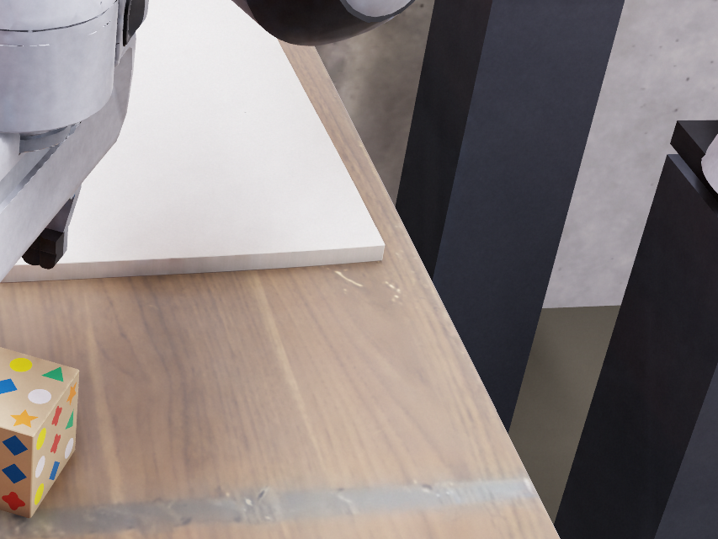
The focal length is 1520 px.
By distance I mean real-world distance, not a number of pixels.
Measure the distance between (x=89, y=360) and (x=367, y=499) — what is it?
0.178m

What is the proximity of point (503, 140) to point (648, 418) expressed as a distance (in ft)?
1.464

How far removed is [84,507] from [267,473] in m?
0.096

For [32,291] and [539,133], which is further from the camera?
[539,133]

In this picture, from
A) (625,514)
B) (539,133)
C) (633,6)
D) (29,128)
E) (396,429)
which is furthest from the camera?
(633,6)

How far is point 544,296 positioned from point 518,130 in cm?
23.0

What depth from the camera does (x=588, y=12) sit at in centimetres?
148.3

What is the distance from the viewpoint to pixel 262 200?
0.978 metres

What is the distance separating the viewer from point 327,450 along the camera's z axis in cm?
81.1

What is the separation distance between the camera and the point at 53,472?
755 millimetres

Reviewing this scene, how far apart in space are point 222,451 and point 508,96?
0.798 meters

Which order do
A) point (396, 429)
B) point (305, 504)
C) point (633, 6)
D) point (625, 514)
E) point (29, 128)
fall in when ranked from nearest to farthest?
point (29, 128)
point (305, 504)
point (396, 429)
point (625, 514)
point (633, 6)

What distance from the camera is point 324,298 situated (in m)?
0.923

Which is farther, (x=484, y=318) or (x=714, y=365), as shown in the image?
(x=484, y=318)

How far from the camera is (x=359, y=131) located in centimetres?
218.2

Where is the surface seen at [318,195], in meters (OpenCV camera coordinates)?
(-0.026, -0.048, 0.991)

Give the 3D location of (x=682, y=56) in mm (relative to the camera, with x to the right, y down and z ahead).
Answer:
(481, -316, 2251)

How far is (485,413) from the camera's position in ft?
2.807

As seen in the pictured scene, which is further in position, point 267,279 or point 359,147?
point 359,147

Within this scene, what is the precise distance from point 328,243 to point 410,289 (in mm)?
58

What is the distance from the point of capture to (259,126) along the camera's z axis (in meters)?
1.054

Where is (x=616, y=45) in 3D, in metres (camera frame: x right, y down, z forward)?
(0.376, -0.326, 2.209)

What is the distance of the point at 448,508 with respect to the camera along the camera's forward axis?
788mm
